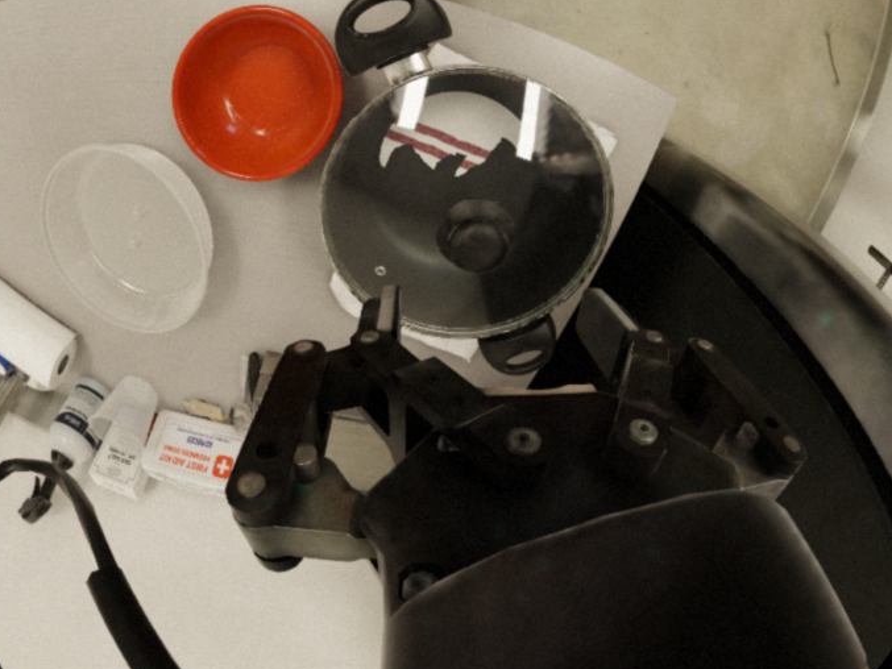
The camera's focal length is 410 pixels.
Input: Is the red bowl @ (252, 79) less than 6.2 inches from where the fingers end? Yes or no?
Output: no
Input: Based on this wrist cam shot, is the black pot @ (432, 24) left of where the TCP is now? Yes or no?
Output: yes
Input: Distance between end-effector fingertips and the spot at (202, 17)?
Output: 15.5 inches
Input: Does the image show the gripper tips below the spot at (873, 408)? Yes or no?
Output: no
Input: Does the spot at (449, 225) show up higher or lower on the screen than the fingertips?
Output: higher
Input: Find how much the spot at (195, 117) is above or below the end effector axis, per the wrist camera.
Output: 3.4 inches up
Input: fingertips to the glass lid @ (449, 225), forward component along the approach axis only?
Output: 5.4 inches
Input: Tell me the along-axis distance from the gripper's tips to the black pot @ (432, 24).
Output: 5.7 inches
